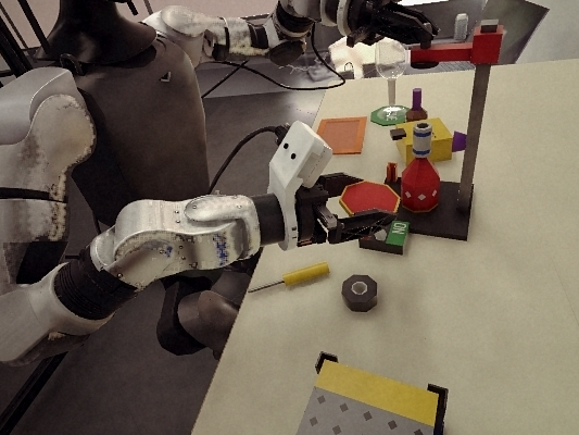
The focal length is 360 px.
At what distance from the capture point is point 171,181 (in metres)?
0.517

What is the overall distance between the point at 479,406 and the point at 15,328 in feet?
1.394

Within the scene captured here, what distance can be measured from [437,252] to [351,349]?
0.189 meters

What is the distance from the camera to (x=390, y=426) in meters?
0.279

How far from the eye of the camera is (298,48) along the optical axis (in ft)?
2.079

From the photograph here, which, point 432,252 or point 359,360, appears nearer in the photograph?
point 359,360

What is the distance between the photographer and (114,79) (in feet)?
1.368

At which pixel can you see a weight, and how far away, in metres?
(368, 299), 0.438 metres

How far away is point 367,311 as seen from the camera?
44.9 cm

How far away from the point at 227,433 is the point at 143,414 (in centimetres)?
103.1

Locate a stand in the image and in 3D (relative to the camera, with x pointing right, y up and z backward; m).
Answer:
(449,210), at (0.245, 0.011, -0.543)

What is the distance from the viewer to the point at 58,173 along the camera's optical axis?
1.167ft

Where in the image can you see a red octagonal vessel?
(420, 199)

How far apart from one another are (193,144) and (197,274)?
0.248 m

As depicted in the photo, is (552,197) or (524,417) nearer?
(524,417)

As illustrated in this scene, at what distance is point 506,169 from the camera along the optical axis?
0.608 meters

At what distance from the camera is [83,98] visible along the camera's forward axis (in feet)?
1.292

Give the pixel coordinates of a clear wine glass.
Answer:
[386, 62]

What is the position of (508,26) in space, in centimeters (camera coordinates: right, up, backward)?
(75.4, 65.4, -120.7)

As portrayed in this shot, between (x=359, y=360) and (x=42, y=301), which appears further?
(x=359, y=360)

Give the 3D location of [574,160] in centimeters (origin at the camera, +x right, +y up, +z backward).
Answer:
(48.3, 9.7, -59.1)

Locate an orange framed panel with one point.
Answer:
(350, 134)
